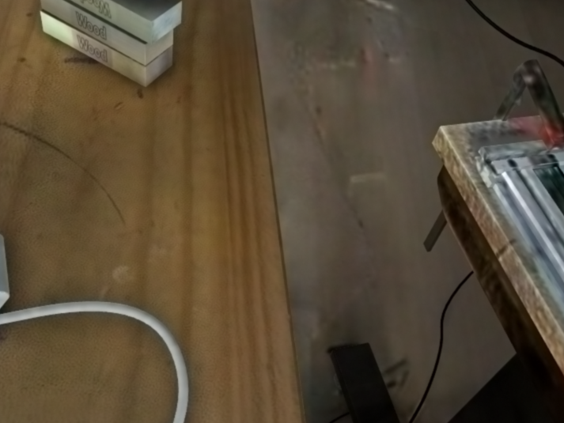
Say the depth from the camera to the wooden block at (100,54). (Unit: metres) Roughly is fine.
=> 0.36 meters
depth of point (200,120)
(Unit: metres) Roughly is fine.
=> 0.35 meters
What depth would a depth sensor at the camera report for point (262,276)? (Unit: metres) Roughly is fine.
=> 0.29 meters
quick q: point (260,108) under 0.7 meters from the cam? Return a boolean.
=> true
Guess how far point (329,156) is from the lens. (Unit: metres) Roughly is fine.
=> 1.64 meters
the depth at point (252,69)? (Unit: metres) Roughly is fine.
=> 0.38 meters
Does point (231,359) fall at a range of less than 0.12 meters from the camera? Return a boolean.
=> false
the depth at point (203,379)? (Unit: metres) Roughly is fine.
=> 0.26 meters
